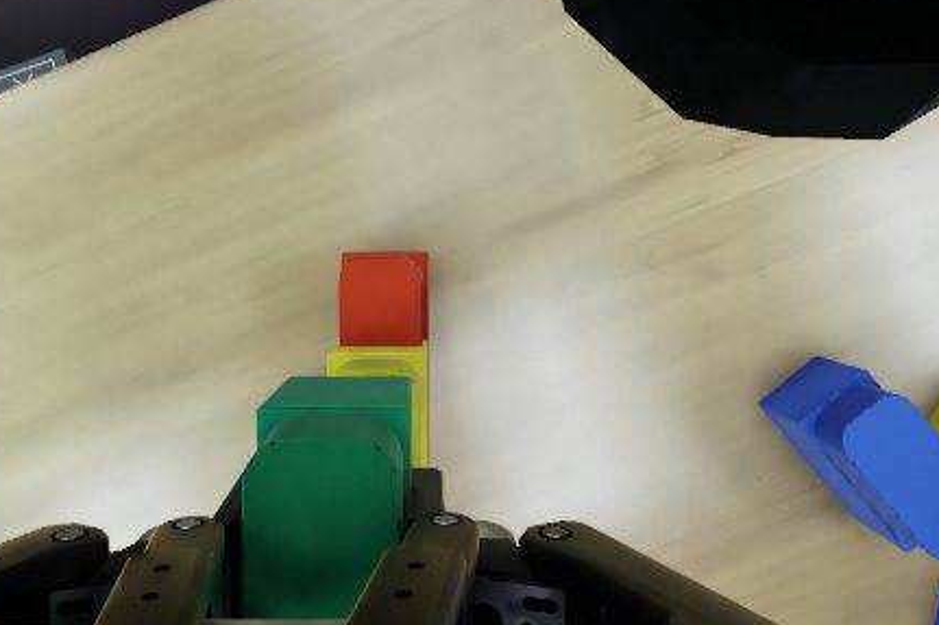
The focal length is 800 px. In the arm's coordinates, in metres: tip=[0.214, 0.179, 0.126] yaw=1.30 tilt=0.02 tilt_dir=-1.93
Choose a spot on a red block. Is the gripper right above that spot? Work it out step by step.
Red block: pixel (388, 303)
Where the gripper would land: (365, 455)
Gap right in the picture ≈ 0.004 m
Gap up in the picture ≈ 0.042 m
Picture right, in the arm's axes = (cos(yaw), sin(yaw)) = (cos(1.30), sin(1.30)) = (0.267, 0.964)
Picture up, in the arm's axes = (-sin(yaw), cos(yaw)) = (-0.964, 0.267)
Move = gap right · picture right + gap up · picture up = 0.004 · (0.267, 0.964) + 0.042 · (-0.964, 0.267) = (-0.039, 0.015) m
Goal = tip + move = (0.214, 0.179) + (-0.039, 0.015) = (0.175, 0.194) m
Distance to move = √((-0.039)² + 0.015²) = 0.042 m
Lined up (within 0.02 m)? 0.042 ≥ 0.02, so no
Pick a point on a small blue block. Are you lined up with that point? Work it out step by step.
Small blue block: pixel (813, 408)
Where the gripper would land: (365, 455)
Gap right in the picture ≈ 0.157 m
Gap up in the picture ≈ 0.002 m
Picture right, in the arm's axes = (cos(yaw), sin(yaw)) = (cos(1.30), sin(1.30)) = (0.267, 0.964)
Picture up, in the arm's axes = (-sin(yaw), cos(yaw)) = (-0.964, 0.267)
Move = gap right · picture right + gap up · picture up = 0.157 · (0.267, 0.964) + 0.002 · (-0.964, 0.267) = (0.040, 0.152) m
Goal = tip + move = (0.214, 0.179) + (0.040, 0.152) = (0.254, 0.331) m
Distance to move = √(0.040² + 0.152²) = 0.157 m
Lined up (within 0.02 m)? 0.157 ≥ 0.02, so no
